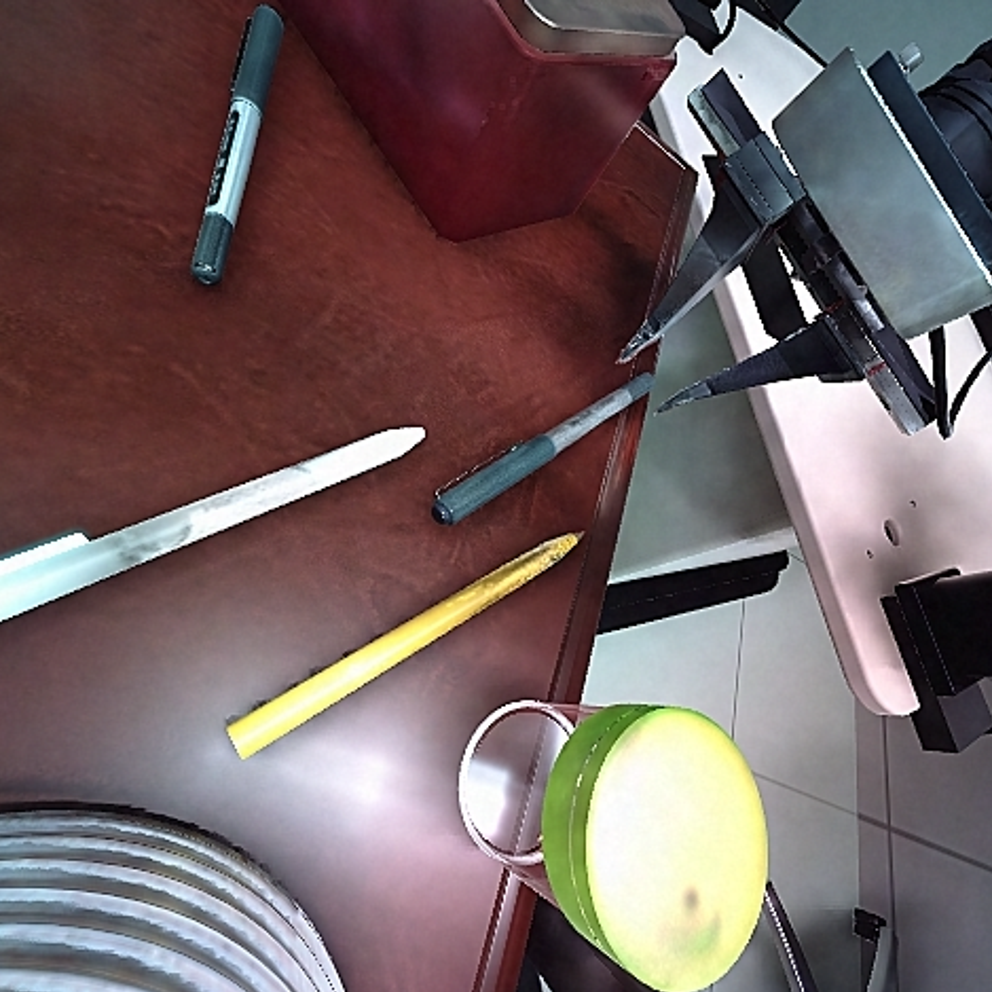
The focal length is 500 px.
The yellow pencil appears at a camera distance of 6.4 inches.
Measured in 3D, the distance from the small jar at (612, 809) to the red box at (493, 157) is 8.3 inches.
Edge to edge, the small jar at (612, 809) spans 2.0 inches.
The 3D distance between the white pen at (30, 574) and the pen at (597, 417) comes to 7.4 inches.
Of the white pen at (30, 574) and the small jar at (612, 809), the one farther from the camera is the white pen.
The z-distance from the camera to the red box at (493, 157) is 7.3 inches.
